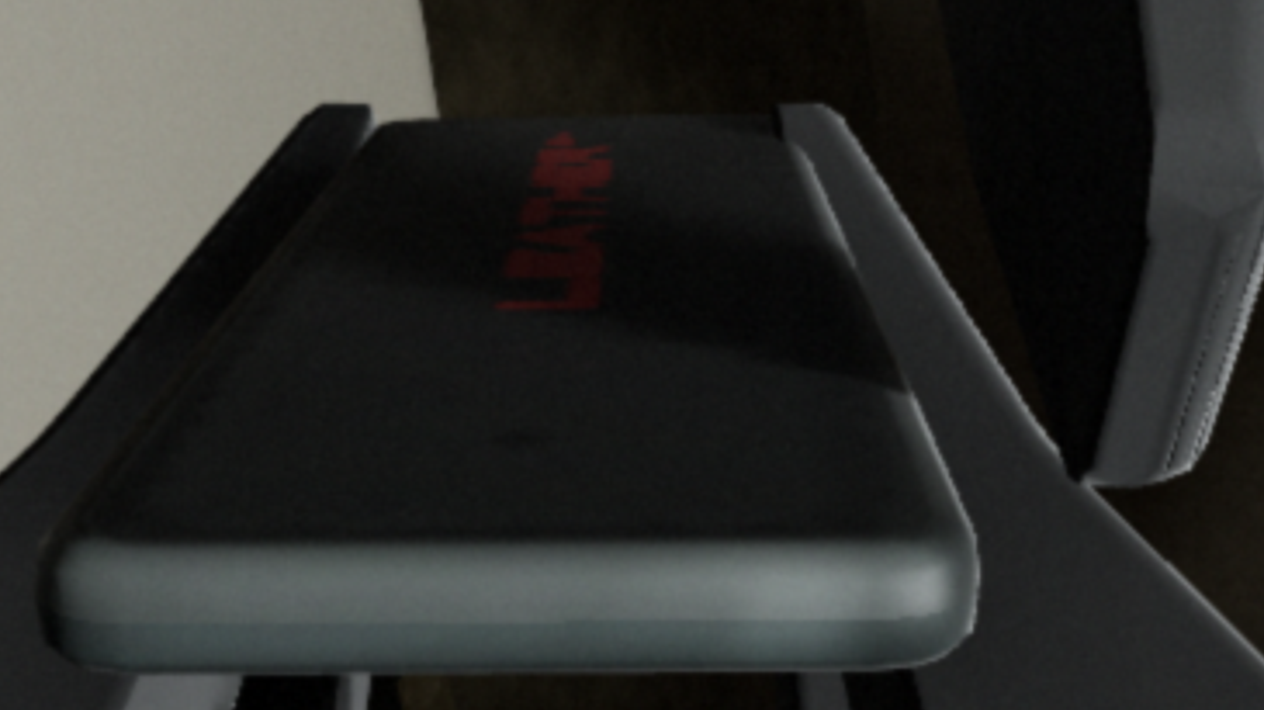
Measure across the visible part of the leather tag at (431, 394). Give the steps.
Physical size ~ 2.1 cm
Edge pixels: (156, 397), (913, 391)
Size in pixels = sqrt((913 - 156)**2 + (397 - 391)**2) = 757 px
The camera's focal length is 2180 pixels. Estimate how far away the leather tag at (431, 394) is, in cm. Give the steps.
Depth = focal length * physical size / size in pixels = 2180 * 2.1 / 757 = 6.0 cm
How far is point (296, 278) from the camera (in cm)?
7.4
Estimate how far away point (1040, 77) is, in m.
0.06
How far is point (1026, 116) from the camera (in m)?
0.06
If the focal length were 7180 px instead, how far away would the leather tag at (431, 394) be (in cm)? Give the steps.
Depth = focal length * physical size / size in pixels = 7180 * 2.1 / 757 = 19.9 cm
